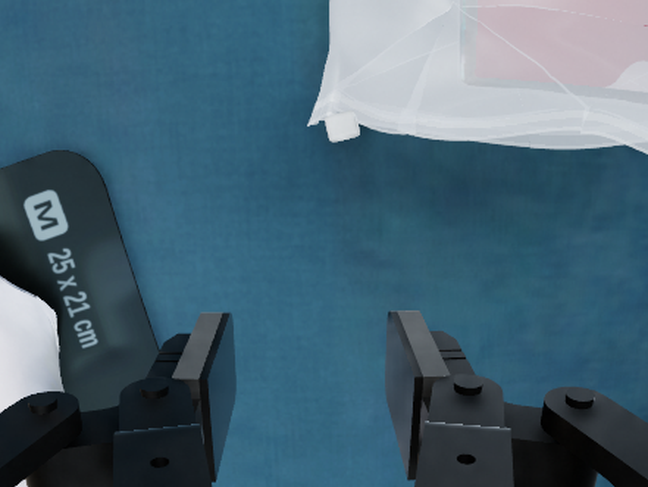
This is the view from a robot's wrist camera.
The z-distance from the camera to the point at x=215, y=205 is 27.3 centimeters.
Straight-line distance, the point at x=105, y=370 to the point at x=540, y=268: 19.0 centimeters.
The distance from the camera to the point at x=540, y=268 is 28.2 centimeters.
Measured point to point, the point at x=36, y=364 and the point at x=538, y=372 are 21.6 centimeters apart.
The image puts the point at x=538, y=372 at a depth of 29.5 centimeters.
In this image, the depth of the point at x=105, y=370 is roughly 28.8 centimeters.
